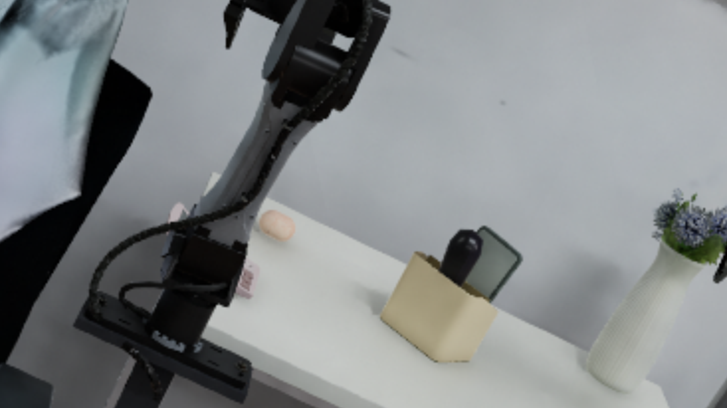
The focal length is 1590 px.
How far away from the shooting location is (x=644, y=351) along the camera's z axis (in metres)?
2.44

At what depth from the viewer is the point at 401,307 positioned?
87.77 inches

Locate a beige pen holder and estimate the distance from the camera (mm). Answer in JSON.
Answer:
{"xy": [438, 317], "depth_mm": 2193}

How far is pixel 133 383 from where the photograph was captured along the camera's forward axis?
1.81 metres

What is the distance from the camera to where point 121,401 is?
181.9 cm

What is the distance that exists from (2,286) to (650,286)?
985 mm

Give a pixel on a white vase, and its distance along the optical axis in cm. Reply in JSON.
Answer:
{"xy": [644, 333], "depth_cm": 243.2}

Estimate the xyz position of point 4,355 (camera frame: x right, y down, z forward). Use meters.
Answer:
(-0.456, 0.193, 2.018)

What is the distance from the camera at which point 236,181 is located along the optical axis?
1.73 metres

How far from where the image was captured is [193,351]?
5.915 feet

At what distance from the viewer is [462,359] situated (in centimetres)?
224.5

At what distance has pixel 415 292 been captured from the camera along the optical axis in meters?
2.22

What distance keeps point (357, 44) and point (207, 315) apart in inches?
14.62

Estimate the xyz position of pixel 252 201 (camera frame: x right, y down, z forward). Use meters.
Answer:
(-0.121, -0.003, 1.733)

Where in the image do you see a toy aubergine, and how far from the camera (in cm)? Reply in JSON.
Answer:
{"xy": [462, 260], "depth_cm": 218.1}

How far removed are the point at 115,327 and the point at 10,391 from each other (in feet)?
0.45

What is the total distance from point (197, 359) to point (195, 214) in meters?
0.16
